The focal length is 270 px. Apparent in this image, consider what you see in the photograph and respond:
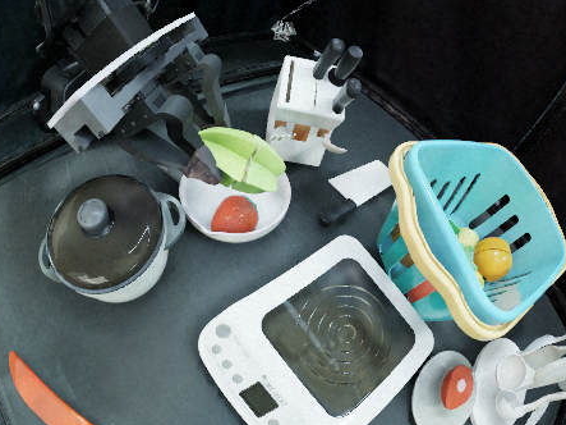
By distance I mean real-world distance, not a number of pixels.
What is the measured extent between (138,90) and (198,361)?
0.21 metres

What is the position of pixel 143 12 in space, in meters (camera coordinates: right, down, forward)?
(-0.177, -0.258, 0.247)

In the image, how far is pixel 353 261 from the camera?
250mm

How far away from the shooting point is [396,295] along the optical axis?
23.9 cm

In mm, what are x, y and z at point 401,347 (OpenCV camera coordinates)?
(110, 124, 211)

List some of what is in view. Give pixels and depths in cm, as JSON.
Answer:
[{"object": "teal basket", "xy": [528, 199], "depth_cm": 25.6}, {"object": "toy ladle", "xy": [510, 369], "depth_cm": 19.5}, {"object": "green toy vegetable", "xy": [239, 142], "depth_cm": 19.4}, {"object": "white toy induction cooker", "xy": [328, 387], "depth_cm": 18.3}, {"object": "lidded pot", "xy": [115, 248], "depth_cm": 17.7}]

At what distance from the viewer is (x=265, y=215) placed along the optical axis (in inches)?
11.65

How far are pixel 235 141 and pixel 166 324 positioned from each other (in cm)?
17.2

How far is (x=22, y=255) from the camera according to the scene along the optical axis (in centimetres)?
20.3

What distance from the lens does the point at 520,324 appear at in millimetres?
280

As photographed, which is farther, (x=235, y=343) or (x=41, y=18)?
(x=235, y=343)

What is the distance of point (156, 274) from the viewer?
214 millimetres

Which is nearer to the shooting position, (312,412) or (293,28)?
(312,412)

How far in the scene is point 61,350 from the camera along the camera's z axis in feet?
0.56

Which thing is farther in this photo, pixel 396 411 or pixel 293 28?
pixel 293 28

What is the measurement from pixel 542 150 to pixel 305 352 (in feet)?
1.49

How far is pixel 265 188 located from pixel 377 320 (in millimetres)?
154

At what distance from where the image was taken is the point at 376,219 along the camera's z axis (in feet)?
1.08
